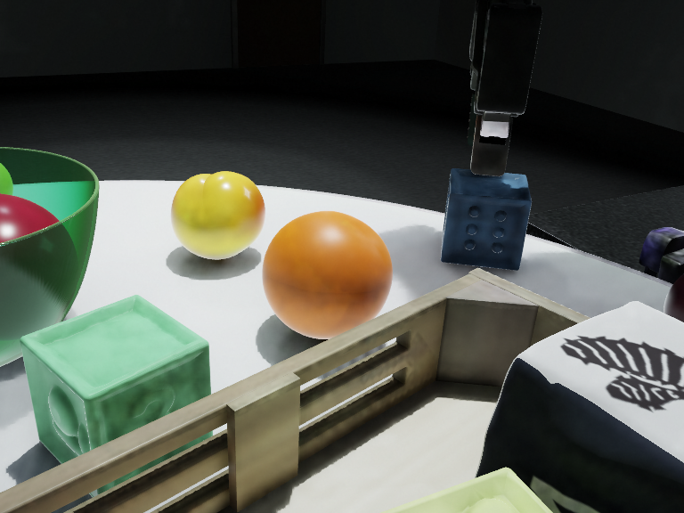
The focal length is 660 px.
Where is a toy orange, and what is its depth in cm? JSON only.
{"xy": [331, 259], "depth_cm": 33.0}
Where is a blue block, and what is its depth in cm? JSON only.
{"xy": [486, 223], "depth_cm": 45.3}
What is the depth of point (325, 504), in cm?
25.9
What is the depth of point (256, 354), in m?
0.35
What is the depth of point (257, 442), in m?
0.25
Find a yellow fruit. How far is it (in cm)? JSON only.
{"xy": [212, 211], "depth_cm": 41.6}
